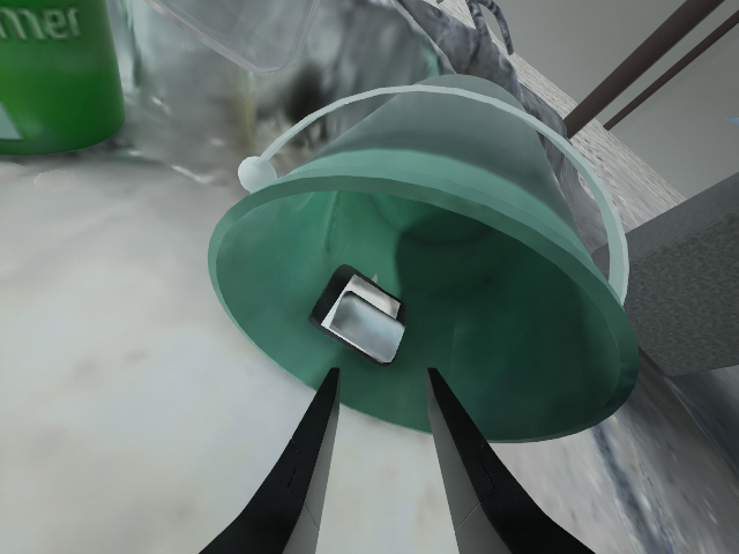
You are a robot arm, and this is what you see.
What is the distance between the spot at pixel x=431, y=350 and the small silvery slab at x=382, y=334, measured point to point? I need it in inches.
2.3 inches
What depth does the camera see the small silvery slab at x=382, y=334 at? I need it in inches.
7.1 inches
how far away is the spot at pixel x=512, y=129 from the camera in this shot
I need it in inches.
4.8 inches
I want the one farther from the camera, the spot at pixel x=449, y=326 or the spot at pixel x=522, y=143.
the spot at pixel x=449, y=326
